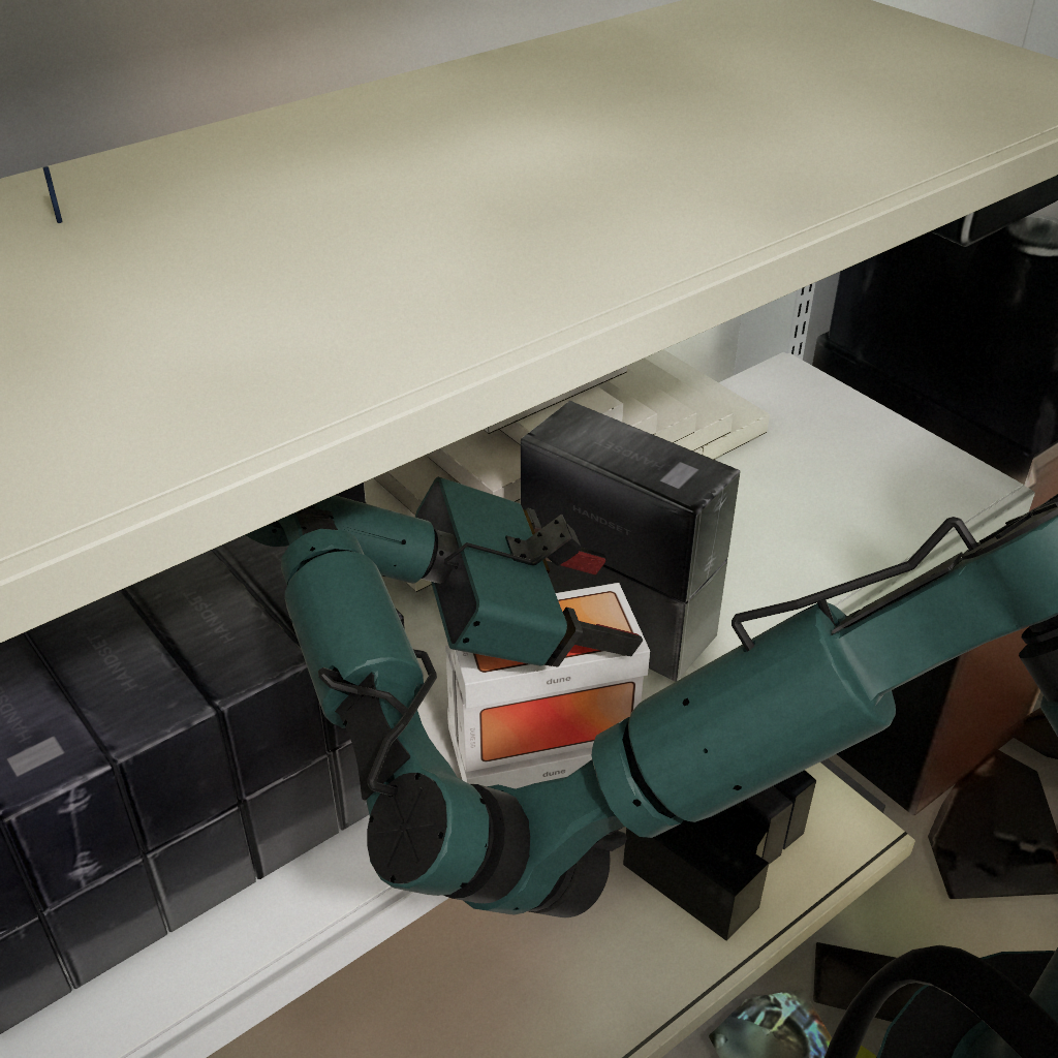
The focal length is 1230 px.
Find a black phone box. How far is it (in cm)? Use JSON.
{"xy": [640, 487], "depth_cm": 102.0}
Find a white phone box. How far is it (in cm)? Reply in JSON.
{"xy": [470, 703], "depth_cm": 94.4}
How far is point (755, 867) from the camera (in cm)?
157.4
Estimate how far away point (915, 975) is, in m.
1.07
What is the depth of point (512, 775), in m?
1.01
